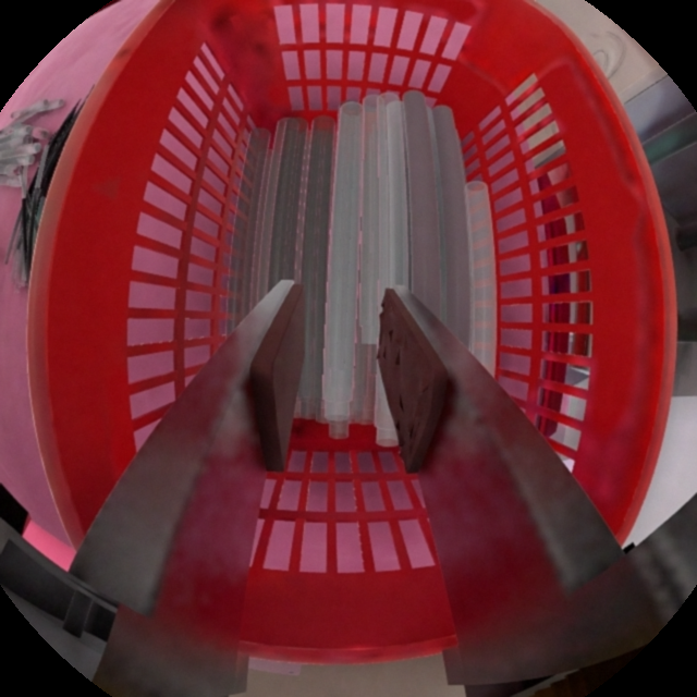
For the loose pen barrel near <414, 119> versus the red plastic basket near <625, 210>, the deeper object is the loose pen barrel.
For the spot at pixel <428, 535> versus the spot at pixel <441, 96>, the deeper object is the spot at pixel <441, 96>.
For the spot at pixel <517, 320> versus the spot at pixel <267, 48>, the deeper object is the spot at pixel <517, 320>.
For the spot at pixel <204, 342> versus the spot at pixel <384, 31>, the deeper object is the spot at pixel <384, 31>.
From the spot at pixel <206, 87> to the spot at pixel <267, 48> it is 4.0 centimetres.
